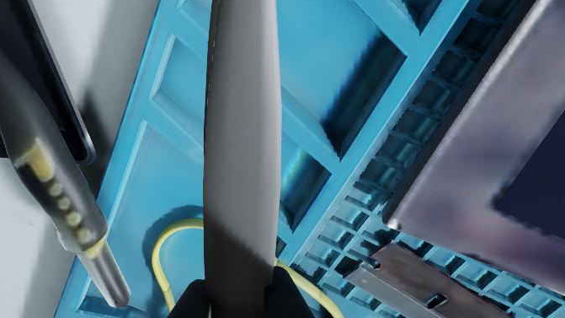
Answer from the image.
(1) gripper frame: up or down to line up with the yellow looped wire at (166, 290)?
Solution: down
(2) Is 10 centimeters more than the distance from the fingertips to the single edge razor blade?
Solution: yes
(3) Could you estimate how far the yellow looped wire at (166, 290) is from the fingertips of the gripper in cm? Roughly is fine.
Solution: 9 centimeters
